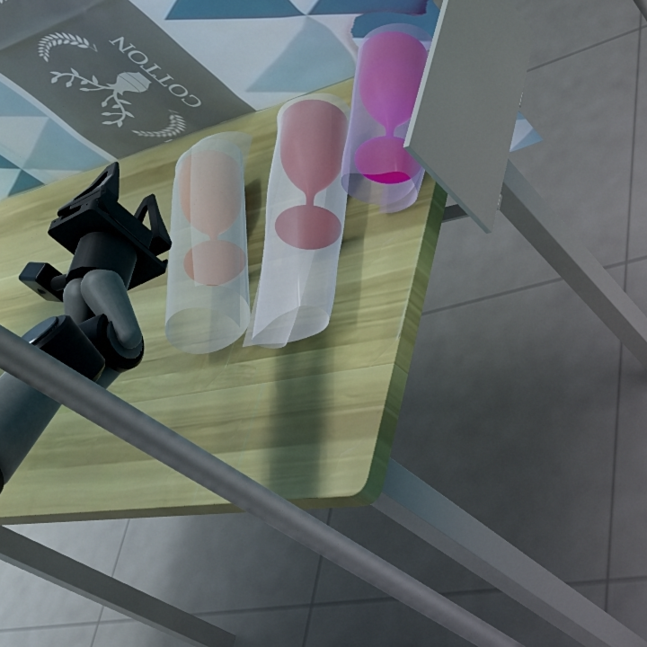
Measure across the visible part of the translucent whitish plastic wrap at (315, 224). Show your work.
Real size ≈ 8.7 cm
Opposite edges: (266, 217), (343, 228)
Apparent size = sqrt((343 - 266)^2 + (228 - 217)^2) = 78 px
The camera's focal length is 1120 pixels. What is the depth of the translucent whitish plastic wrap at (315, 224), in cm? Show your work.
Depth = focal length * real size / apparent size = 1120 * 8.7 / 78 = 124.9 cm
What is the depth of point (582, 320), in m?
2.020
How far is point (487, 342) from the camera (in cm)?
213.2
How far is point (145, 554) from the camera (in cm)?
240.8
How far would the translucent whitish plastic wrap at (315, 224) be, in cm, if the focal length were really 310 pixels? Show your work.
Depth = focal length * real size / apparent size = 310 * 8.7 / 78 = 34.6 cm
